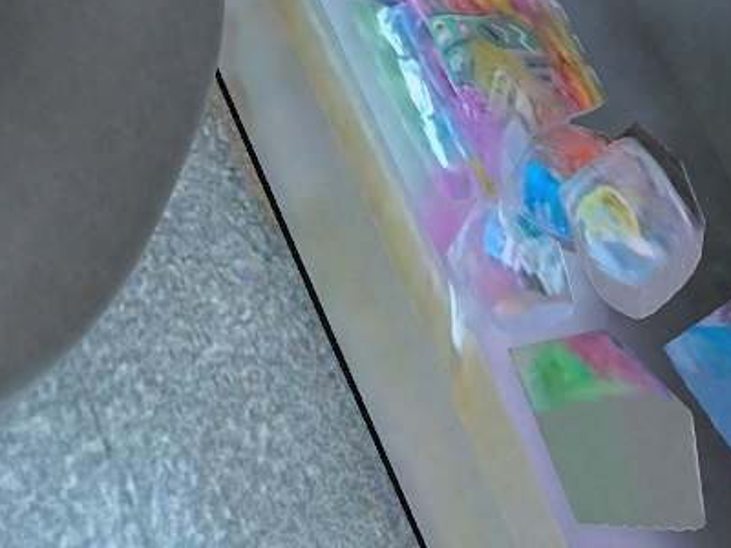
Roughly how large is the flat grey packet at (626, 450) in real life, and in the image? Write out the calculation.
True span ≈ 16.0 cm
Edges: (580, 334), (658, 529)
Span in the image = √((658 - 580)² + (529 - 334)²) = 210 px
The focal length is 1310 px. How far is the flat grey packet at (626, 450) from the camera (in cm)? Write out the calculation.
Depth = focal length · true span / span in the image = 1310 · 16.0 / 210 = 99.8 cm
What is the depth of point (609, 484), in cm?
98.8
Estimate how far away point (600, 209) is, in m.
1.071
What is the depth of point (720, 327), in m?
1.140
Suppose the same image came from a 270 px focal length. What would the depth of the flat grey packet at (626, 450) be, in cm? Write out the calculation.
Depth = focal length · true span / span in the image = 270 · 16.0 / 210 = 20.6 cm
